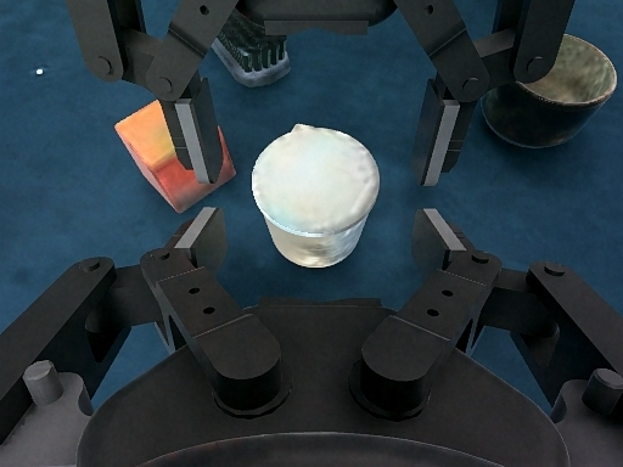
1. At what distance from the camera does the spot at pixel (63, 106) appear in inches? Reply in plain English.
Somewhere near 9.5 inches.
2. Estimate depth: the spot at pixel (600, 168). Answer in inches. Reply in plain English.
About 8.5 inches.
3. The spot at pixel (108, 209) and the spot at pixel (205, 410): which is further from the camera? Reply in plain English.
The spot at pixel (108, 209), it's more distant.
